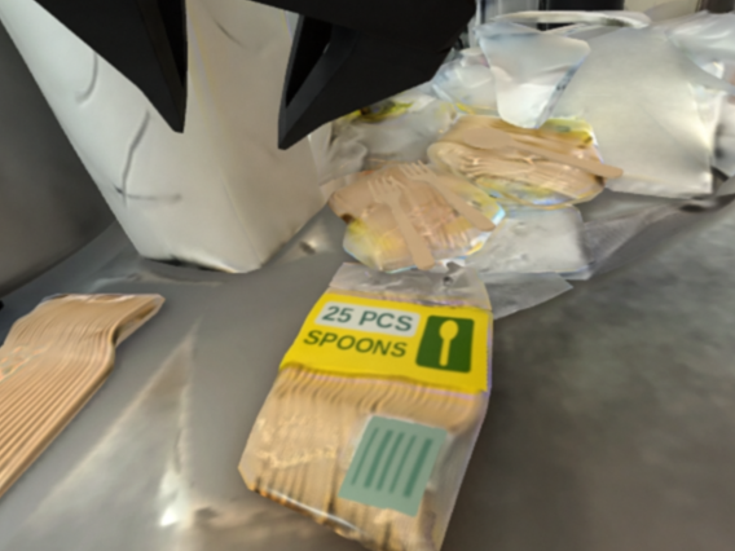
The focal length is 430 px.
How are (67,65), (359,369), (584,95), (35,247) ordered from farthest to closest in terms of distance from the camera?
(584,95)
(35,247)
(67,65)
(359,369)

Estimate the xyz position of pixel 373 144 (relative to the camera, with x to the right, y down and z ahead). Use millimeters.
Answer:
(6, -118, 390)

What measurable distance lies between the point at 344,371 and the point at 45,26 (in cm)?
24.3

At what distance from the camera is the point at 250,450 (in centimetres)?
17.8

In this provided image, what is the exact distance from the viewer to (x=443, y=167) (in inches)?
14.41

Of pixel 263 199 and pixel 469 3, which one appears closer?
pixel 469 3

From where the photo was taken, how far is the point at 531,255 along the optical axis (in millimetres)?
257

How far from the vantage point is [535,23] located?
0.521 meters

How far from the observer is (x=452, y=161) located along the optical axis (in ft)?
1.158

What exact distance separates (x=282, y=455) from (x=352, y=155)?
0.897 feet

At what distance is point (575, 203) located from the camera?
0.306m

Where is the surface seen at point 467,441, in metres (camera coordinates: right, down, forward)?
(0.038, 0.062, 0.161)

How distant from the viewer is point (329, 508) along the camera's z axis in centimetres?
14.9

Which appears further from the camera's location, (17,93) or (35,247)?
(35,247)

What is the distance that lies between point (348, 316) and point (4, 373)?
0.208 metres

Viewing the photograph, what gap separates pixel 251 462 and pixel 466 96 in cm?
36.9

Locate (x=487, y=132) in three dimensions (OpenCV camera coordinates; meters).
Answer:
(0.101, -0.120, 0.363)

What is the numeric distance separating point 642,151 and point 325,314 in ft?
0.854

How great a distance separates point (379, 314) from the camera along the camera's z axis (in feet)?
0.785

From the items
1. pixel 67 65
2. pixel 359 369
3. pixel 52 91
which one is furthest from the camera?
pixel 52 91

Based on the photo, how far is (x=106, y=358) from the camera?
25.5 cm

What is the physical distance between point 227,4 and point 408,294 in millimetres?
207

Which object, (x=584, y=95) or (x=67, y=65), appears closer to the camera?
(x=67, y=65)
